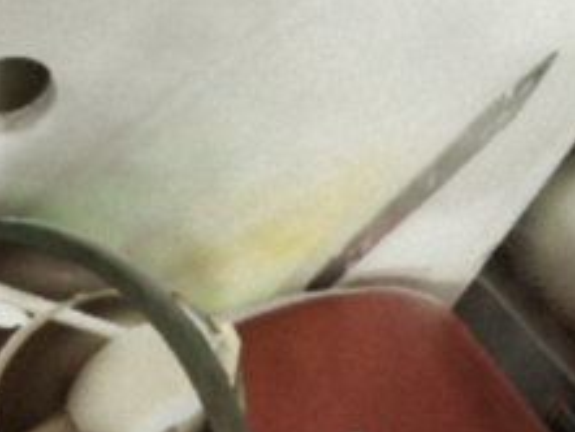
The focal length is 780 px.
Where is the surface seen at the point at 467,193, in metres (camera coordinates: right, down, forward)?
(0.066, -0.009, 0.296)

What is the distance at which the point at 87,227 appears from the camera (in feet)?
0.690

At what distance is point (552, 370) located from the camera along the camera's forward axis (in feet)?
1.541

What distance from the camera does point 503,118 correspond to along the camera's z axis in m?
0.260

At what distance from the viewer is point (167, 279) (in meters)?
0.250

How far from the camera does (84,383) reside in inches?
10.49

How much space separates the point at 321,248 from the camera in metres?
0.279

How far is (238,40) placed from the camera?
181 millimetres

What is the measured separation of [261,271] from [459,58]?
0.099 m

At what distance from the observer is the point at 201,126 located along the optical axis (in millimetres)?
199

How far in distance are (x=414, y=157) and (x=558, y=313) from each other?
134mm

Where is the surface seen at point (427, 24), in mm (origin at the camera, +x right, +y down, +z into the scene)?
(37, -51, 208)

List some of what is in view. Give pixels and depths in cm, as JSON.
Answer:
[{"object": "white cutting board", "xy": [334, 42], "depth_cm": 19.7}, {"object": "knife", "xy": [370, 235], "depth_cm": 28.3}]
